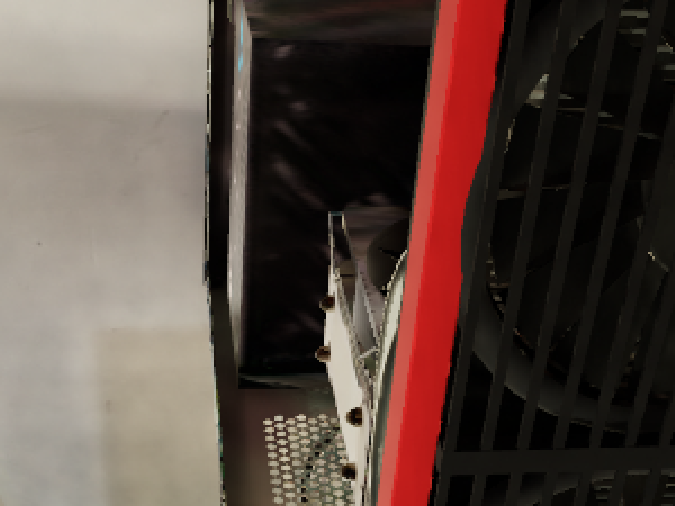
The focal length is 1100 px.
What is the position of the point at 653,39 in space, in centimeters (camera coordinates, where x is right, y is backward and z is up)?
(5.1, -17.7, 3.4)

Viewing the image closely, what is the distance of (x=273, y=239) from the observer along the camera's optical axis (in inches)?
17.97

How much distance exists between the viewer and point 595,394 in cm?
21.9

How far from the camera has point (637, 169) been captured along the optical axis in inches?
7.69

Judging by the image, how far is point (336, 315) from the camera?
0.380m

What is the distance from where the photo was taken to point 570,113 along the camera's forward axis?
194 millimetres

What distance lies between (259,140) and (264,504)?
14.3 cm

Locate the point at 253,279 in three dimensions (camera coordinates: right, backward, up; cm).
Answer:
(-3.6, -46.5, -1.2)

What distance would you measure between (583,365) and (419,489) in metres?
0.042

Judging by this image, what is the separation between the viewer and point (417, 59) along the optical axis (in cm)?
42.6

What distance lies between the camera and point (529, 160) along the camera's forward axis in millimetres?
192

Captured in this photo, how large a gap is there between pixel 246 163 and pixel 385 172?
57 mm

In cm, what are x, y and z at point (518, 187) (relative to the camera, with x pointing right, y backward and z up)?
(3.2, -19.2, 1.1)

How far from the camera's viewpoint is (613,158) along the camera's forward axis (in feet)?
0.642

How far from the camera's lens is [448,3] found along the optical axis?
18.0 centimetres
